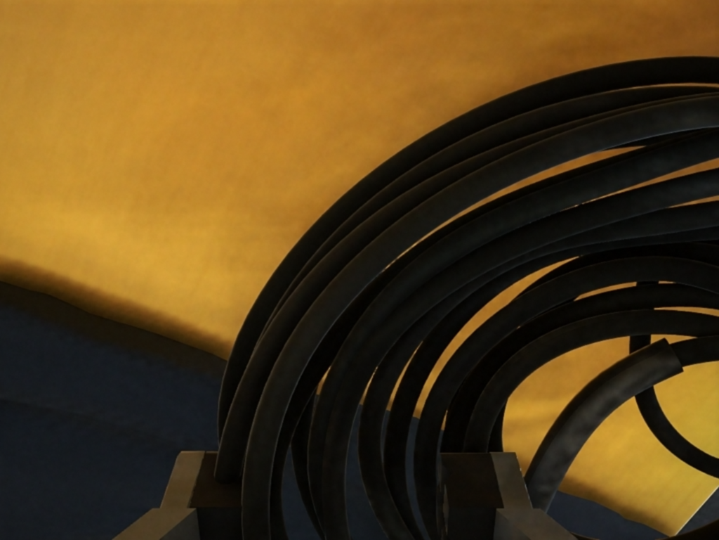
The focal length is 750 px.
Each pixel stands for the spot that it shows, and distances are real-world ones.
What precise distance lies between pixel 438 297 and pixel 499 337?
20mm

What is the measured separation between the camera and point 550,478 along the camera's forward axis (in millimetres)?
146

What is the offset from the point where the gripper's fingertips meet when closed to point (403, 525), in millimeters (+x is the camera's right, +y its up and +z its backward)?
(12, -14, -10)

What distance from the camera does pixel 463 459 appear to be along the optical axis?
14.1 cm

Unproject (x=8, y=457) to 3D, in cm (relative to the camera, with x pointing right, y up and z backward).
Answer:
(-10.5, -5.6, -22.4)

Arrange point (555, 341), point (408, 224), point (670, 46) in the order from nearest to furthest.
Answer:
point (408, 224) → point (555, 341) → point (670, 46)

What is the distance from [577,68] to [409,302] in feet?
0.35

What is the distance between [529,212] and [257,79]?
0.10m

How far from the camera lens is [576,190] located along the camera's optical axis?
0.419 feet

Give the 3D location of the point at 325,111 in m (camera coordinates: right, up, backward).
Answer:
(-0.009, 0.043, -0.205)

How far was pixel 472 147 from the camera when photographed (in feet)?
0.44

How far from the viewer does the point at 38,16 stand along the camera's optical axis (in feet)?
0.63

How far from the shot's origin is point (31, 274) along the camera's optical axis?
0.724ft

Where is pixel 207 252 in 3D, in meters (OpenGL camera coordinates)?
(-0.045, 0.005, -0.220)

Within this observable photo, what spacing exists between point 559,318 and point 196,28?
11.9cm

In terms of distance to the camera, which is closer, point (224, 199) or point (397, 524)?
point (397, 524)

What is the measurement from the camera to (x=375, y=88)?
0.20 m

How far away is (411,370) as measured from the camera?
153 mm

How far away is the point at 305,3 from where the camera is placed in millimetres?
193

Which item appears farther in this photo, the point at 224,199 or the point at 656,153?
the point at 224,199

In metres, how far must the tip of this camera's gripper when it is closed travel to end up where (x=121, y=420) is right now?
0.09

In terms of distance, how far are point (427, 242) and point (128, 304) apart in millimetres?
120

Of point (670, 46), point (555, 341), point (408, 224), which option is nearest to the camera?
point (408, 224)

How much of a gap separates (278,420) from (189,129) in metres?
0.11

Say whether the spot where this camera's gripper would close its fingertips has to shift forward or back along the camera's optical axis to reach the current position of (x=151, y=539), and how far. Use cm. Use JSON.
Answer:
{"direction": "back", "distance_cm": 2.8}

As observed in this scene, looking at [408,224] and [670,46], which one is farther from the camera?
[670,46]

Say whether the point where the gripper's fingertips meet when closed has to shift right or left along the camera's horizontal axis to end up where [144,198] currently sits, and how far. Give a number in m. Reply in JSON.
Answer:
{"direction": "left", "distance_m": 0.059}
